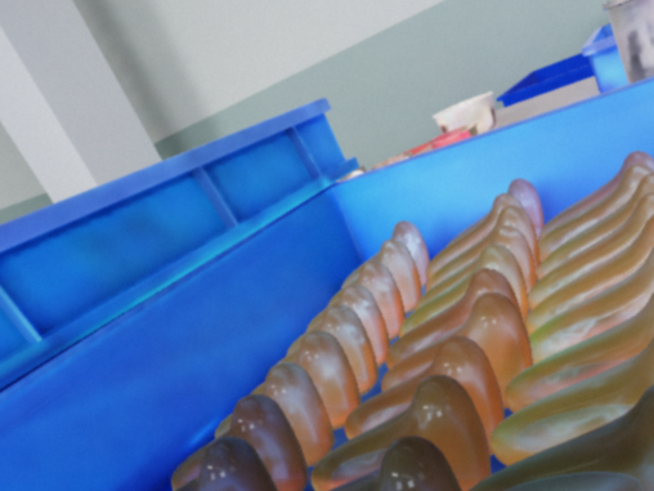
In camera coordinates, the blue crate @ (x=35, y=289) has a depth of 34 centimetres.
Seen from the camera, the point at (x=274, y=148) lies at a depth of 50 centimetres.
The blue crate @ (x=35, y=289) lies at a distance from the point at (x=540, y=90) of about 187 centimetres.
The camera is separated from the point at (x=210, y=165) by 45 centimetres.
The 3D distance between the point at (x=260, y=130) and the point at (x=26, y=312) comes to 22 centimetres.
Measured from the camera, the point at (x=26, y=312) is 34 centimetres away.
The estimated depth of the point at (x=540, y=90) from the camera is 187 centimetres.
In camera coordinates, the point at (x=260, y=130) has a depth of 48 centimetres.
